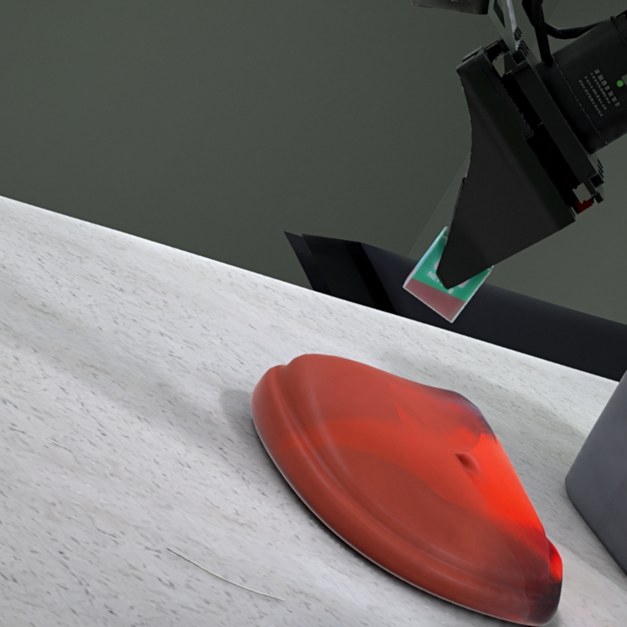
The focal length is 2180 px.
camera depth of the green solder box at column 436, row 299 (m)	1.18
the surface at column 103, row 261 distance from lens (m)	1.44
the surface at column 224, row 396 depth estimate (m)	1.31
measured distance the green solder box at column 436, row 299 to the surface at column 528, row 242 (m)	0.06
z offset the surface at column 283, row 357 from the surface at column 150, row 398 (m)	0.22
